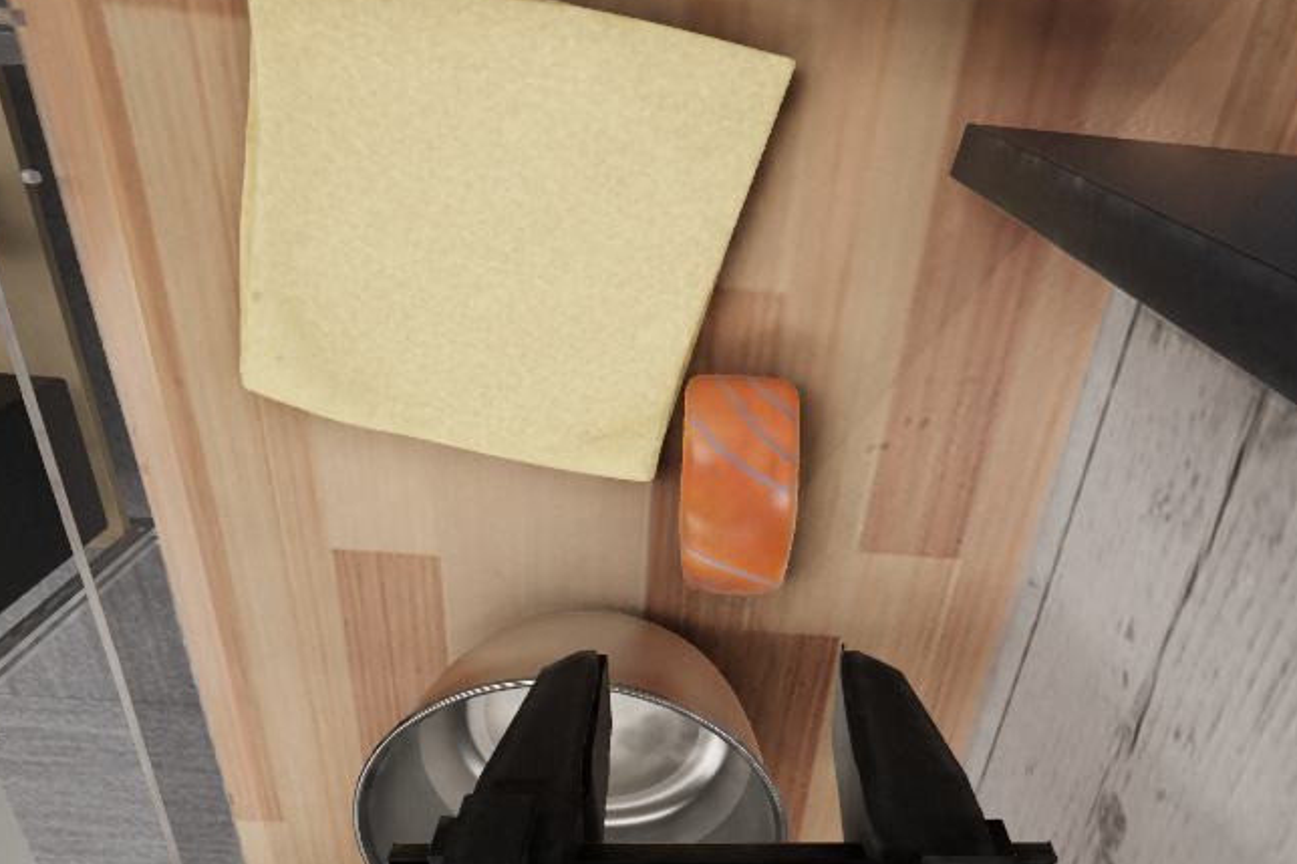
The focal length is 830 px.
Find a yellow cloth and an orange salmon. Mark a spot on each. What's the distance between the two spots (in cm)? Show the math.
Yellow cloth: at (542, 228), depth ≈ 18.4 cm
Orange salmon: at (738, 548), depth ≈ 20.3 cm
Gap in the image plane ≈ 8.5 cm
Depth gap = 20.3 − 18.4 = 1.9 cm
Total distance = √(gap in the image plane² + depth gap²) = √(8.5² + 1.9²) = 8.7 cm
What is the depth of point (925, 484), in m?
0.224
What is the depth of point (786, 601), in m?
0.242
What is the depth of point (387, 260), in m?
0.189
